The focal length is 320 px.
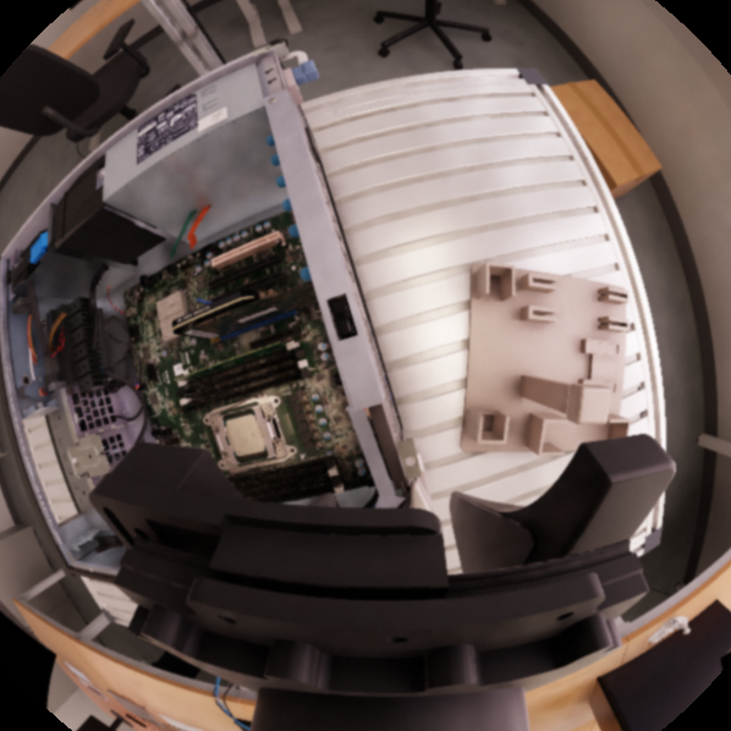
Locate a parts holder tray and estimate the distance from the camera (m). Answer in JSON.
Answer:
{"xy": [573, 371], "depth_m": 0.321}

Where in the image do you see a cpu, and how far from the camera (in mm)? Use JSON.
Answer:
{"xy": [240, 438], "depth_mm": 329}

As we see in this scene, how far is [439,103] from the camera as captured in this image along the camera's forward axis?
321mm

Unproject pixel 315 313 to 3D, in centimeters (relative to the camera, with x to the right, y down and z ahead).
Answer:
(-5.1, -5.3, 32.4)

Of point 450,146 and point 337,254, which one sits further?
point 450,146

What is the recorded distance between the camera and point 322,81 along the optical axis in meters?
1.11

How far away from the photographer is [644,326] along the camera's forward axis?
1.050 ft

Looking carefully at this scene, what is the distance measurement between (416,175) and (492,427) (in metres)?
0.30

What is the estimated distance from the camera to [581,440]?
323 mm

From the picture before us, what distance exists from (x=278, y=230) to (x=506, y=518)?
0.34m

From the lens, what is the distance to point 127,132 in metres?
0.18

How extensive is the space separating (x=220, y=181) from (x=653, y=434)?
23.84 inches

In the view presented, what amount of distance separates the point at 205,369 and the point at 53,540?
0.31 meters

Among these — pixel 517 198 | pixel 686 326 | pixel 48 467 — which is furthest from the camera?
pixel 686 326

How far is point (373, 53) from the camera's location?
1078mm

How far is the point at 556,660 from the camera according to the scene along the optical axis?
2.5 cm

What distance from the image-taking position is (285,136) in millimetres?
166

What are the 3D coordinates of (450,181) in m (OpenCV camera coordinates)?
(0.100, -0.216, 0.327)

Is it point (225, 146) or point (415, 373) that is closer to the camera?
point (225, 146)
